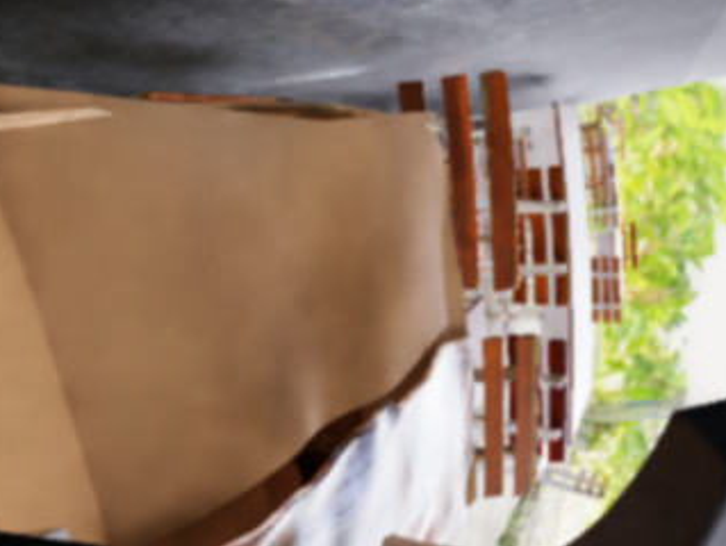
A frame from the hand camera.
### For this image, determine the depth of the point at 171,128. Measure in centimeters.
21.8 cm

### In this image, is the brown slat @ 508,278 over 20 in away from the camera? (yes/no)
Yes

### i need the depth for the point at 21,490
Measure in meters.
0.160 m

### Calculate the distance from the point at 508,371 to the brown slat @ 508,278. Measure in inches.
13.1 in

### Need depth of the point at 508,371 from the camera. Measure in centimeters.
141.6 cm

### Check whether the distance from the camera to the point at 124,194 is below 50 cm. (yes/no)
Yes

